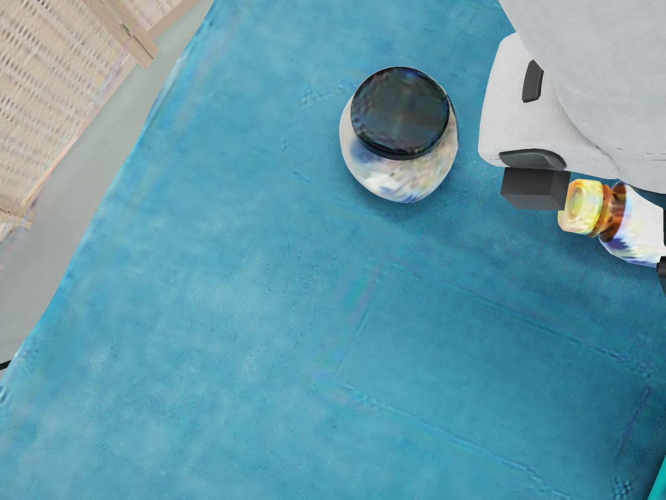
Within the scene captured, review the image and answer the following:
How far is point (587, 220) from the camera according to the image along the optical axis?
378mm

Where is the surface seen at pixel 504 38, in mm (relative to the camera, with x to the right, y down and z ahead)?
(87, -106, 260)

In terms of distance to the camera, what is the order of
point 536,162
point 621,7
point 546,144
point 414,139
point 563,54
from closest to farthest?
point 621,7 < point 563,54 < point 546,144 < point 536,162 < point 414,139

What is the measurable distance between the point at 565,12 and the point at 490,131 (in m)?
0.13

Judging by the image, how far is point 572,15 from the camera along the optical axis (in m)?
0.12

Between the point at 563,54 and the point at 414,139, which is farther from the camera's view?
the point at 414,139

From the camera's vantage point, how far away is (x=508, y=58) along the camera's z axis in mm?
254

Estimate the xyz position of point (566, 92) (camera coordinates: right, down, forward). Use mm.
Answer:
(86, -58, 191)

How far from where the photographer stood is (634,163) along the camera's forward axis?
199 mm

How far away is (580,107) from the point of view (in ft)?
0.62

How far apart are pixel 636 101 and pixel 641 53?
2.8cm

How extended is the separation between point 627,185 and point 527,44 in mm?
268

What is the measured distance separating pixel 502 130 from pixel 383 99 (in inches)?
5.31

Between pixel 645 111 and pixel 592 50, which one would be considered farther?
pixel 645 111

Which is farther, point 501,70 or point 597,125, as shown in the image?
point 501,70

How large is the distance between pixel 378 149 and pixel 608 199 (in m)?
0.17

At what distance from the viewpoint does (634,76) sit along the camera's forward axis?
14.0cm

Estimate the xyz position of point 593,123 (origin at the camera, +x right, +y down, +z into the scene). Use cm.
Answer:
(9.5, -4.6, 18.8)

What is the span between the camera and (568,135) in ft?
0.70

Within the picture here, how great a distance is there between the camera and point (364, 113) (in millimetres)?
361

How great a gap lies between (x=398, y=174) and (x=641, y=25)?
25.7 cm

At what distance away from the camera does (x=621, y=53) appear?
5.21 inches

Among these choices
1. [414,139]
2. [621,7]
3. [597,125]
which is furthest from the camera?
[414,139]
